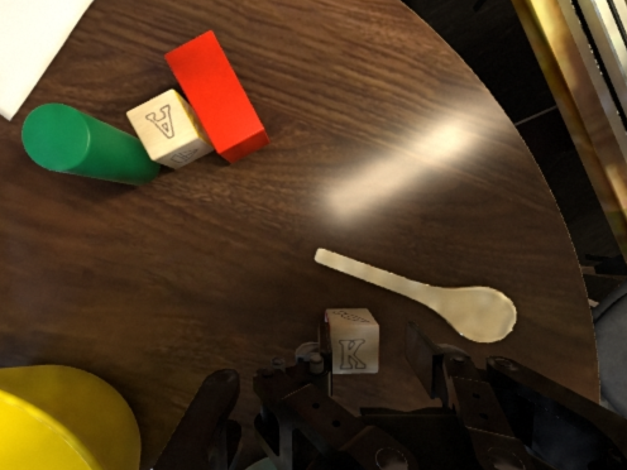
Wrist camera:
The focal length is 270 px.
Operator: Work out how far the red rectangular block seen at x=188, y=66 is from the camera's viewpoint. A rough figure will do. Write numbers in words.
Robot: Fourteen centimetres.
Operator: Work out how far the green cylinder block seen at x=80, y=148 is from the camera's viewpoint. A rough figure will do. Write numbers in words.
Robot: Twelve centimetres.
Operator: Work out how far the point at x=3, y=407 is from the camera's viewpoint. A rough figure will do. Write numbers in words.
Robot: Eighteen centimetres.
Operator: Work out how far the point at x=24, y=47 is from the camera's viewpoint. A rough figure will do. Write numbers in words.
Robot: Sixteen centimetres.
